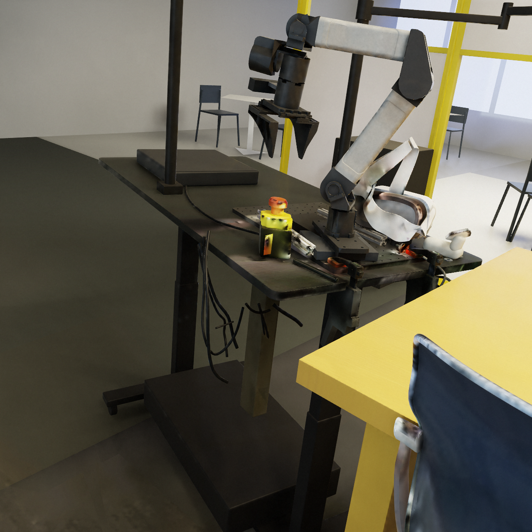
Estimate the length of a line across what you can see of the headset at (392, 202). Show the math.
Actual size ~ 20.3 cm
Edge pixels: (379, 157), (403, 241)
Size in the image = sqrt((403 - 379)**2 + (241 - 157)**2) = 87 px
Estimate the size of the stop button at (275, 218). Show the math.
Actual size ~ 13.0 cm
Edge pixels: (274, 258), (277, 197)
Size in the image = sqrt((277 - 274)**2 + (258 - 197)**2) = 61 px
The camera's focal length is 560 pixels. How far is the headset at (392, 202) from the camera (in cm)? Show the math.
Depth = focal length * actual size / size in the image = 560 * 20.3 / 87 = 130.7 cm
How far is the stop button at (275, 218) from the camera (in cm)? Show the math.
Depth = focal length * actual size / size in the image = 560 * 13.0 / 61 = 119.3 cm
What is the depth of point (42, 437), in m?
2.041
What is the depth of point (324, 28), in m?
1.093
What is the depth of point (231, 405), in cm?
201.0
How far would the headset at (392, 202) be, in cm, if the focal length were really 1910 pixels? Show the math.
Depth = focal length * actual size / size in the image = 1910 * 20.3 / 87 = 445.7 cm
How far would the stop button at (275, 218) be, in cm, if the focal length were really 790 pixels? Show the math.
Depth = focal length * actual size / size in the image = 790 * 13.0 / 61 = 168.4 cm
